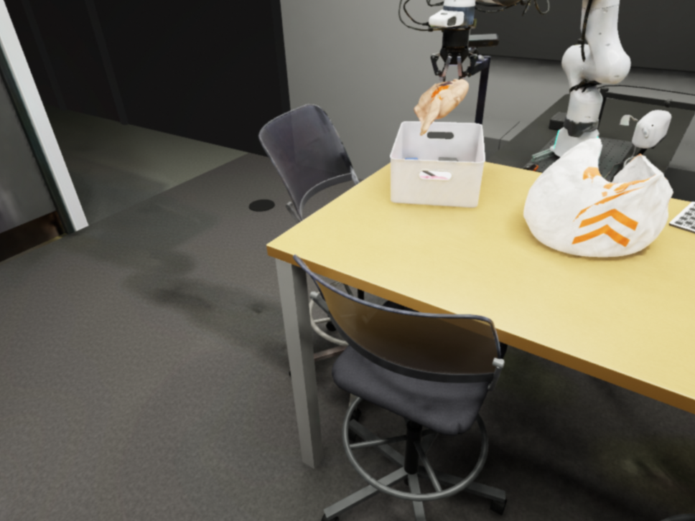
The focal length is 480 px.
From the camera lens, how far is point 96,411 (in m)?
2.149

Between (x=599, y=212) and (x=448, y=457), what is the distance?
1171mm

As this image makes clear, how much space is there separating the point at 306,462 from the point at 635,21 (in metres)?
2.802

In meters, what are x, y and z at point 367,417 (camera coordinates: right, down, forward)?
(0.089, 0.683, 2.073)

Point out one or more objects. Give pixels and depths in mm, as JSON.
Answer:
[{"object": "headset", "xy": [646, 125], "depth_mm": 1620}, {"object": "chair", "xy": [406, 343], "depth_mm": 1061}, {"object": "white basket", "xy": [408, 142], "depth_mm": 1802}, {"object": "white plastic bag", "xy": [600, 212], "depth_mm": 1191}]

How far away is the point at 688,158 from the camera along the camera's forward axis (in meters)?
2.593

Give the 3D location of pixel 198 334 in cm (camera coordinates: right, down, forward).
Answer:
(-79.6, 39.7, 256.0)

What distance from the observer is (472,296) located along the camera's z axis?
113.5 centimetres

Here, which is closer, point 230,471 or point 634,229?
point 634,229

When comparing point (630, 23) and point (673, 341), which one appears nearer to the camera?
point (673, 341)

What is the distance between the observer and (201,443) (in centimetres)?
198.9

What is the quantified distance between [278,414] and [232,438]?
214 mm

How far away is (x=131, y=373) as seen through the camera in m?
2.338

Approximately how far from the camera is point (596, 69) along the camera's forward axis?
1.626m

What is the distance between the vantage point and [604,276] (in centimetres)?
118.5

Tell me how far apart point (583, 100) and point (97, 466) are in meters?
2.332

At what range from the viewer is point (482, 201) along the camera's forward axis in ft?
5.087

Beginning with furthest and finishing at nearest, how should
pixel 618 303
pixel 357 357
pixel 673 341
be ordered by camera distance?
pixel 357 357, pixel 618 303, pixel 673 341
